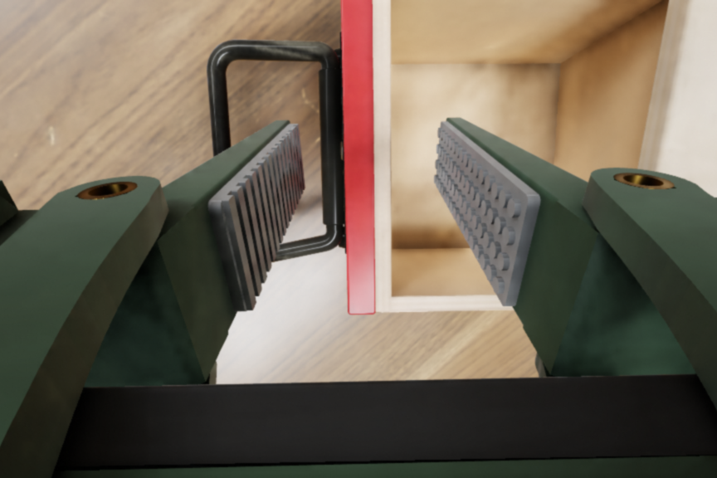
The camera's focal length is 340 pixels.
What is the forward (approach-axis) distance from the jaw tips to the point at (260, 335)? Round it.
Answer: ~4cm
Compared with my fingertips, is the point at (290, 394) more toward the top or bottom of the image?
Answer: bottom
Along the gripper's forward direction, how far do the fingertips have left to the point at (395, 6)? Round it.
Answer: ~4cm
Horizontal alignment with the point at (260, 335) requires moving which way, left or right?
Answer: left
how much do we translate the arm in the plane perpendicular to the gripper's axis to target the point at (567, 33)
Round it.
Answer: 9cm to the right, then 4cm up
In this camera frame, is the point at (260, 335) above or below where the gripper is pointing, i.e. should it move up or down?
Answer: down
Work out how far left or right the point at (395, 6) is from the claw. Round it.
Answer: 1cm to the right
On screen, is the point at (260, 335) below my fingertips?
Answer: yes
